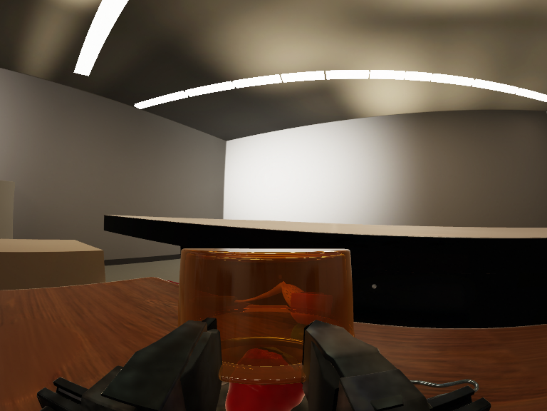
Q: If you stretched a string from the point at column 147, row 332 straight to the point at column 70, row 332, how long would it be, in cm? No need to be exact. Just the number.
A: 8
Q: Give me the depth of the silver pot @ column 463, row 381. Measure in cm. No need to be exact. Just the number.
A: 8
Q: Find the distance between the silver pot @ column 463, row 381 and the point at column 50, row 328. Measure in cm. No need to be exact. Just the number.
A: 32
